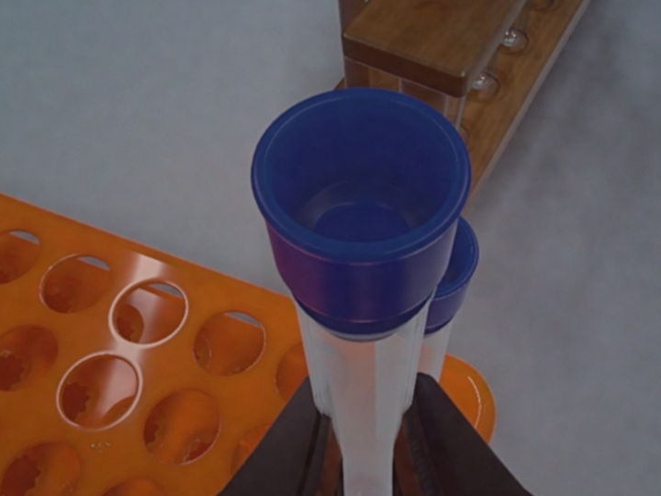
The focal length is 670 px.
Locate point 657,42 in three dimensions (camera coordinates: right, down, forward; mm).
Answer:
(141, -89, 280)

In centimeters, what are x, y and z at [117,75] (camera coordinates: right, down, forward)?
(-8.9, -7.2, 28.5)

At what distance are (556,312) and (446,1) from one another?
0.103m

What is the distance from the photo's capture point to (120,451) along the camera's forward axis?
0.149 metres

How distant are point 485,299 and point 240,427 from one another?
100 mm

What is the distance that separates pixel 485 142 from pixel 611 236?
55 mm

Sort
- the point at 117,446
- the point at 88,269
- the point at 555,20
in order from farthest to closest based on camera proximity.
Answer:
the point at 555,20, the point at 88,269, the point at 117,446

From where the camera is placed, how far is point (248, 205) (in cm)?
24.3

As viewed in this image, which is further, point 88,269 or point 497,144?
point 497,144

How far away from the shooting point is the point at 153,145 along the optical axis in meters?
0.262

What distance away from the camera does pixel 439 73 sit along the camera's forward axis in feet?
0.520

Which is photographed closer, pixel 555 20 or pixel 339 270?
pixel 339 270

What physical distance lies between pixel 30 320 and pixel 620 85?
0.761 ft

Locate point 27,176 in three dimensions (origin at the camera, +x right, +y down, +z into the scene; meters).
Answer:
(-0.113, -0.027, 0.256)

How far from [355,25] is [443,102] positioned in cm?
3.5

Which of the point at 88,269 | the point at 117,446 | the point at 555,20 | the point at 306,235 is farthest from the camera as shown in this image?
the point at 555,20

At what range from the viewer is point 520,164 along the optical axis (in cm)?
24.6

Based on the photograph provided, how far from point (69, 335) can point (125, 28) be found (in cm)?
18.3

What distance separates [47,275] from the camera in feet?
0.579

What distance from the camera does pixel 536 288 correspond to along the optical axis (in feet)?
0.712

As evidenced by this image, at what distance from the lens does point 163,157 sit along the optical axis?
0.258 metres

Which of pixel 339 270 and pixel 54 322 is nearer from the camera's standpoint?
pixel 339 270

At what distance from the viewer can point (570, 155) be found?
247mm
